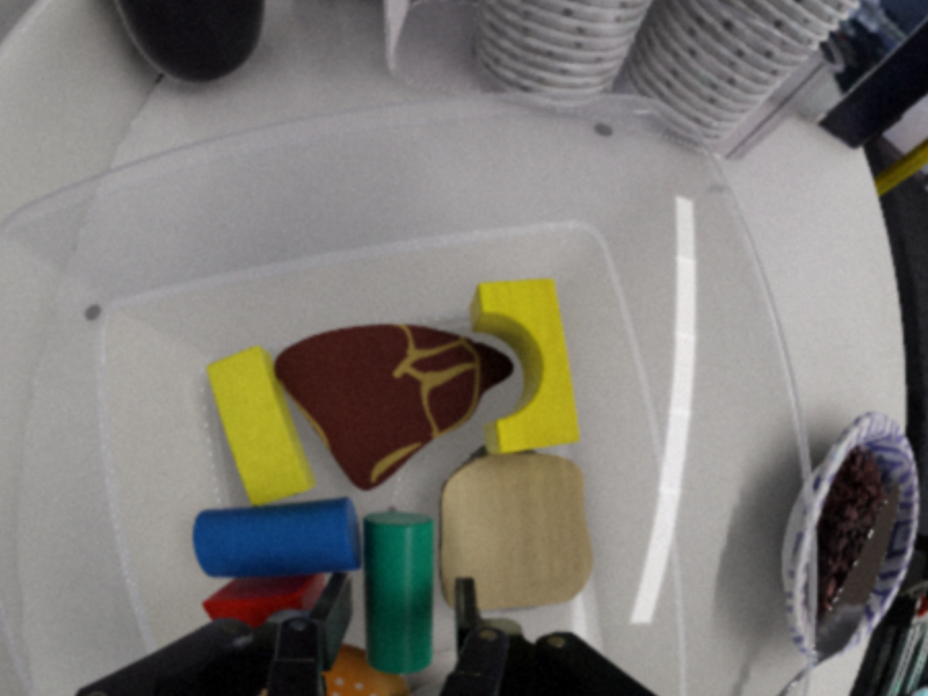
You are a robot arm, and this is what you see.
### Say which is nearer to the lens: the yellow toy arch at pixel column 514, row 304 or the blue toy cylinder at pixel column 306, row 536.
The blue toy cylinder

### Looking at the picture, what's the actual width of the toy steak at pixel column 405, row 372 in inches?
Approximately 2.7 inches

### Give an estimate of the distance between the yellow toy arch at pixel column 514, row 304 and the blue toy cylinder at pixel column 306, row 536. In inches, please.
Approximately 4.5 inches

